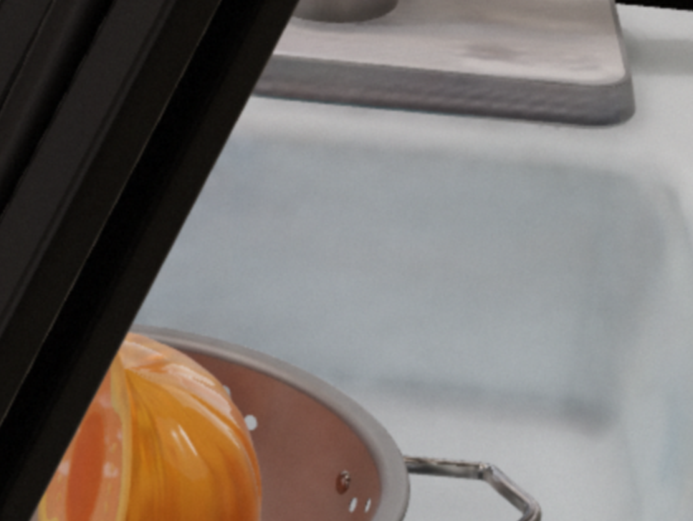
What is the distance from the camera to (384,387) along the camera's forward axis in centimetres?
70.0

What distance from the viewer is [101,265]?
35.8 cm

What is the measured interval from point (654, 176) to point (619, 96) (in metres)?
0.018

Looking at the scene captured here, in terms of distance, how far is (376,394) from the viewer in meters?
0.700

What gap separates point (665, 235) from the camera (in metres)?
0.673

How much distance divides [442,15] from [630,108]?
0.142 ft

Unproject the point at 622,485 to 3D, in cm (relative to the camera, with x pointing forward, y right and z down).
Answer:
(67.7, 5.3, 4.3)

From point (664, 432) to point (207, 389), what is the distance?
0.097 meters

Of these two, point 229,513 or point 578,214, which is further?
point 578,214

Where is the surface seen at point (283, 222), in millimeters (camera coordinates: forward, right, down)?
(682, -12, -7)

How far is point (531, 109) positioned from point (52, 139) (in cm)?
33.9

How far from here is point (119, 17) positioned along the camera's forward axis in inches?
13.69

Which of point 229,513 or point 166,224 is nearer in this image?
point 166,224

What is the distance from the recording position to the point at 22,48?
1.154 feet

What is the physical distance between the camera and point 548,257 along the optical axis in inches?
27.02

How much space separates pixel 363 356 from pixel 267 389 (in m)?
0.065

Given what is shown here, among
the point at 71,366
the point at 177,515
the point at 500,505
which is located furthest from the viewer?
the point at 500,505

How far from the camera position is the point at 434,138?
676mm

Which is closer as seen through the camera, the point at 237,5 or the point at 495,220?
the point at 237,5

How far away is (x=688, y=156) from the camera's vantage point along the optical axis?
676mm

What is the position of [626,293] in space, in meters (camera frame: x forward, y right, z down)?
(0.687, 0.054, 0.006)

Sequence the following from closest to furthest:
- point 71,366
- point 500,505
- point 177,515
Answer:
point 71,366
point 177,515
point 500,505

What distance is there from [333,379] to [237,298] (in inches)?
1.04
